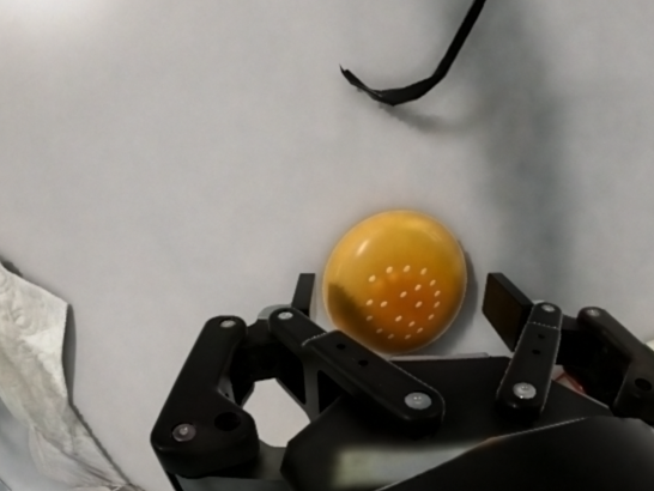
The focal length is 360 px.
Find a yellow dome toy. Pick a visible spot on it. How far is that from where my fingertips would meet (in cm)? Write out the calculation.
Where the fingertips would meet: at (399, 285), depth ≈ 17.2 cm
Yellow dome toy: at (385, 258), depth ≈ 15.6 cm
Forward = object depth - fingertip depth = 15.6 - 17.2 = -1.6 cm
Right of the fingertips ≈ -0.9 cm
Down from the fingertips ≈ -1.4 cm
Distance = sqrt(forward^2 + right^2 + down^2) = sqrt((-1.6)^2 + (-0.9)^2 + (-1.4)^2) = 2.3 cm
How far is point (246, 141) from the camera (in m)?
0.15
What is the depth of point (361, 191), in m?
0.17
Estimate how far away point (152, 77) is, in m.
0.14
